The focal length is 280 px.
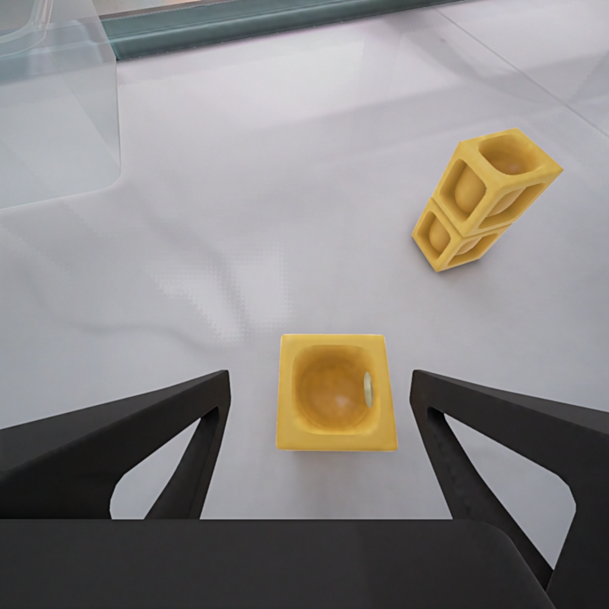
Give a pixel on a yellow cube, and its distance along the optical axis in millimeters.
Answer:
[490, 181], 160 millimeters

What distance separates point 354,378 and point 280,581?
0.332 feet

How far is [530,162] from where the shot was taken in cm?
17.1

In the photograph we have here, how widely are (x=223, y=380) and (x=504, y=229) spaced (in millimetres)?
221

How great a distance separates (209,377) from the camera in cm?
8.6

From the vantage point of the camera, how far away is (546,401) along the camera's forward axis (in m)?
0.058

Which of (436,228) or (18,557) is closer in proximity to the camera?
(18,557)

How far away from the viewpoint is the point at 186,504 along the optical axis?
2.85 inches

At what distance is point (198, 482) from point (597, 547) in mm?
82

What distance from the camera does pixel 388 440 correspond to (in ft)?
0.324

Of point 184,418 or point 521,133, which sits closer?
point 184,418

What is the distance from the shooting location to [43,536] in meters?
0.024

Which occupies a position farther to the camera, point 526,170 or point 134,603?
point 526,170

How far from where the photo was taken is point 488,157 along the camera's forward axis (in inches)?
7.13

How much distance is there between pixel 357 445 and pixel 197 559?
0.281ft

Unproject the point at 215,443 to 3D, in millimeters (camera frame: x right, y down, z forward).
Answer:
(-28, 44, 89)

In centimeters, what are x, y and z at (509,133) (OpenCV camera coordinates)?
(13.0, -10.8, 17.6)

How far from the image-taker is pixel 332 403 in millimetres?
117
